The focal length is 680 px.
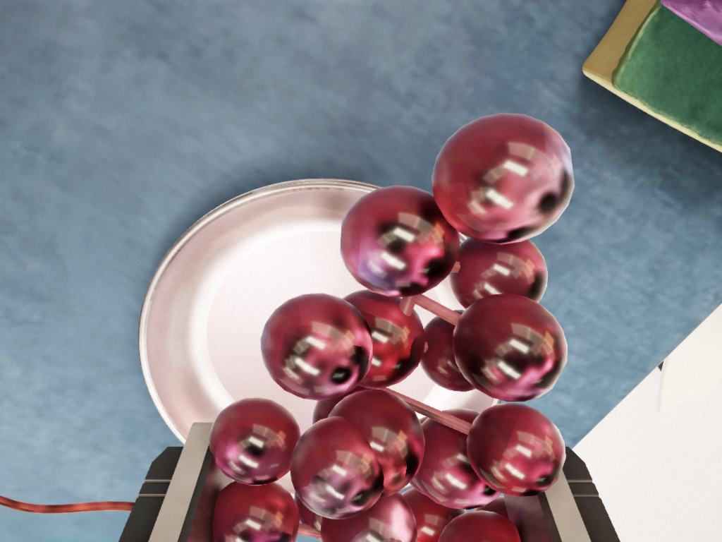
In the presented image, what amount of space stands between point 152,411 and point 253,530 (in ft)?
0.541

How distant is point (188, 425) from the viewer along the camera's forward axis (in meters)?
0.272

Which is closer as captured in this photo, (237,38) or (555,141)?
(555,141)

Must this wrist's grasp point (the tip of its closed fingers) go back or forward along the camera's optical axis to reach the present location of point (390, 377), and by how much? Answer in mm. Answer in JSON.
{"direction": "back", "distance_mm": 23}

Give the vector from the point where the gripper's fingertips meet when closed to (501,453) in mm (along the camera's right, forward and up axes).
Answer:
(23, -33, 10)

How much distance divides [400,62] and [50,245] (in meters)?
0.145

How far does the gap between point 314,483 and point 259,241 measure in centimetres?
14.3

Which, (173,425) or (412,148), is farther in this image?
(173,425)

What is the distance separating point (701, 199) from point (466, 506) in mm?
166

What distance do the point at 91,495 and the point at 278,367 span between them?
0.228 meters

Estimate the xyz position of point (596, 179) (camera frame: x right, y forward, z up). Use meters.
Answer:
(0.084, 0.244, 0.033)

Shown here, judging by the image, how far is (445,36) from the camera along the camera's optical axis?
0.734 feet

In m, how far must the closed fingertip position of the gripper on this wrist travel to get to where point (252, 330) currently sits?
0.120

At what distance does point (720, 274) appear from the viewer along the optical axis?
0.259 meters

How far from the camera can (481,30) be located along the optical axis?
223mm

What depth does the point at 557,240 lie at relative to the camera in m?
0.253

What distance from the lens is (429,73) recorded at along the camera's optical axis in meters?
0.229

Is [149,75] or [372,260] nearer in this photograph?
[372,260]

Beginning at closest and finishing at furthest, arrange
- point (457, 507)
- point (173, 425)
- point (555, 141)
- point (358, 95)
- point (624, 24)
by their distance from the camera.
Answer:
point (555, 141) → point (457, 507) → point (624, 24) → point (358, 95) → point (173, 425)

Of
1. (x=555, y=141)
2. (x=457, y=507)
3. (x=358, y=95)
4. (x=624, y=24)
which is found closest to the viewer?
(x=555, y=141)

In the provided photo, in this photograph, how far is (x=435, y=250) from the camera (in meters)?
0.118

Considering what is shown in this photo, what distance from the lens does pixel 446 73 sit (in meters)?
0.229

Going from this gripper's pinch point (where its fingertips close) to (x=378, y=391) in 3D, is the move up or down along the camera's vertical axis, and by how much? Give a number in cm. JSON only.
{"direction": "up", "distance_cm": 1.9}

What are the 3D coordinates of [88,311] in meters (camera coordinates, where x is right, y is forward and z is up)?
(-0.106, 0.266, -0.016)

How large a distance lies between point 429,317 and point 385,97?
84mm

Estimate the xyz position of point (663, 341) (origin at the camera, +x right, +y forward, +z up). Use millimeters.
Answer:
(120, 271, -28)

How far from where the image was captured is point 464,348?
119 millimetres
